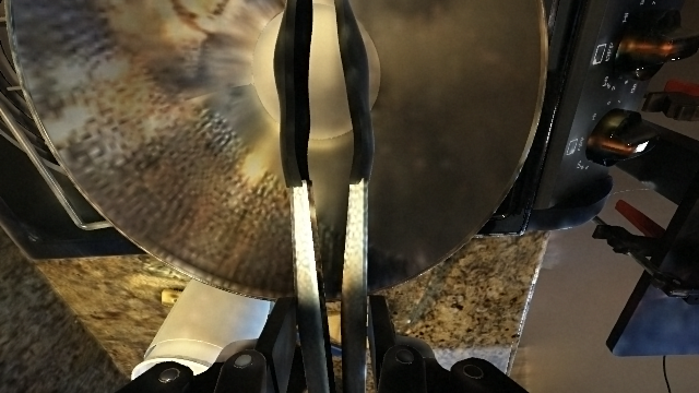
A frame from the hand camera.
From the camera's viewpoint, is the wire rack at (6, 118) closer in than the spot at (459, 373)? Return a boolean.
false

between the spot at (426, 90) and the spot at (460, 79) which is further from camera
spot at (426, 90)

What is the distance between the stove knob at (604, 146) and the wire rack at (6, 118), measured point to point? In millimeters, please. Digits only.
483

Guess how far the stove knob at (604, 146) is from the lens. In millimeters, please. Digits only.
269

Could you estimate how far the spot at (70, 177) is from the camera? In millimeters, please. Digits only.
133

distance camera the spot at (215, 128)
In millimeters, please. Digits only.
216

